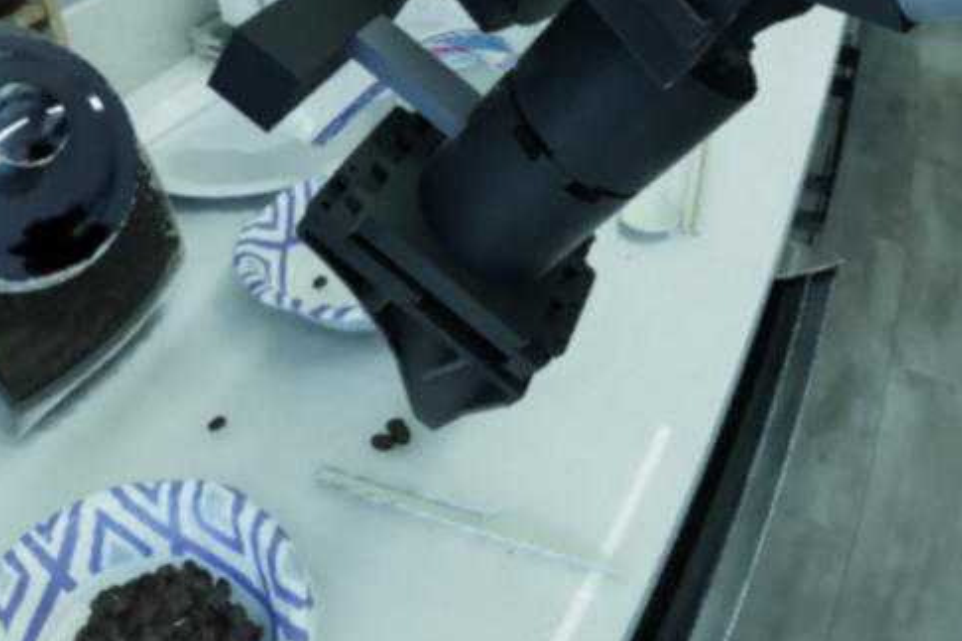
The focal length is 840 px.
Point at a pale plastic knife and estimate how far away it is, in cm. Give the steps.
Position in the image: (439, 514)
Edges: (315, 472), (614, 558)
Size in the image = sqrt((614 - 315)^2 + (558 - 472)^2) = 311 px
Physical size ≈ 14.3 cm
Distance = focal length * physical size / size in the image = 840 * 14.3 / 311 = 38.6 cm
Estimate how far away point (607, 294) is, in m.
0.464
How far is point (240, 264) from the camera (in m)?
0.461
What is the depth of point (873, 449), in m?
1.362
